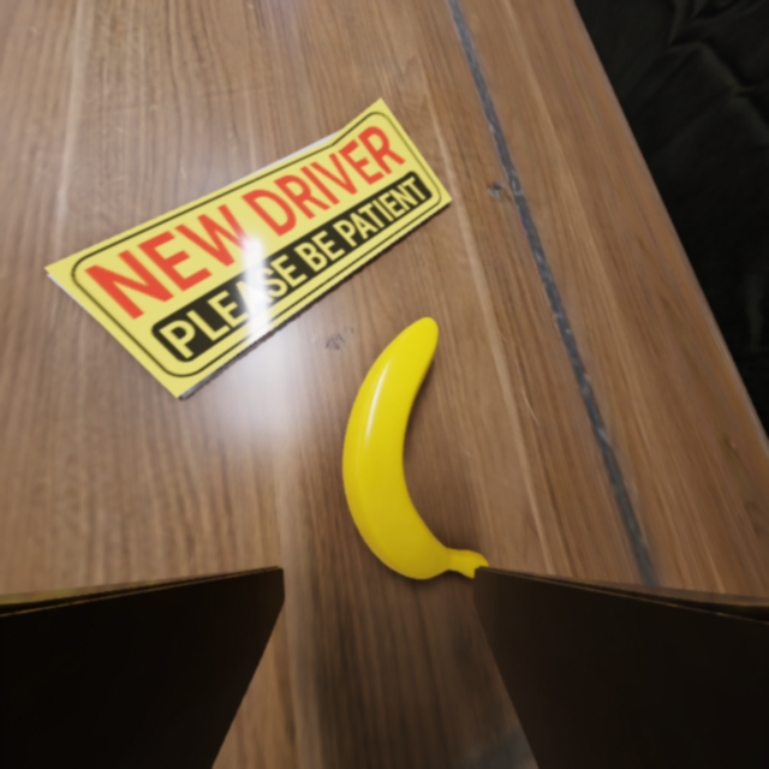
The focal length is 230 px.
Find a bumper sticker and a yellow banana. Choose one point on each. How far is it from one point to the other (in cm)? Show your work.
Bumper sticker: pixel (156, 308), depth ≈ 13.8 cm
Yellow banana: pixel (388, 401), depth ≈ 12.9 cm
Gap across the image ≈ 14.7 cm
Depth gap = 13.8 − 12.9 = 0.9 cm
Straight-line distance = √(gap across the image² + depth gap²) = √(14.7² + 0.9²) = 14.7 cm
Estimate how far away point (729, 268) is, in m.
0.292
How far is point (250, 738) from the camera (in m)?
0.112
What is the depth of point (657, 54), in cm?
31.8
